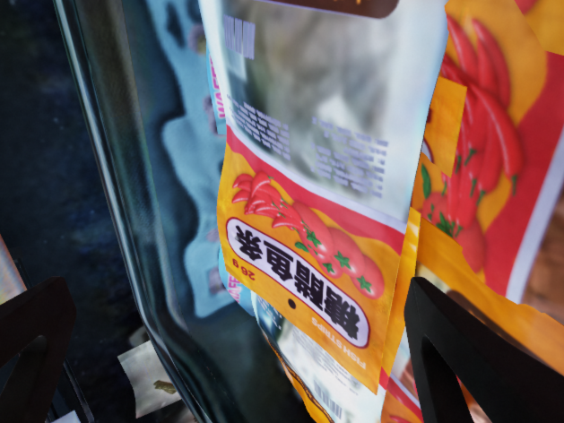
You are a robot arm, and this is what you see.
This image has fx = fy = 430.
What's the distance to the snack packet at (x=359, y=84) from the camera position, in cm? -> About 15.2 cm from the camera.
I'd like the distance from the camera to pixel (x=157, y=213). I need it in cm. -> Approximately 28.6 cm.
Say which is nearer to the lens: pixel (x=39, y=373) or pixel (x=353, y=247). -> Looks like pixel (x=39, y=373).
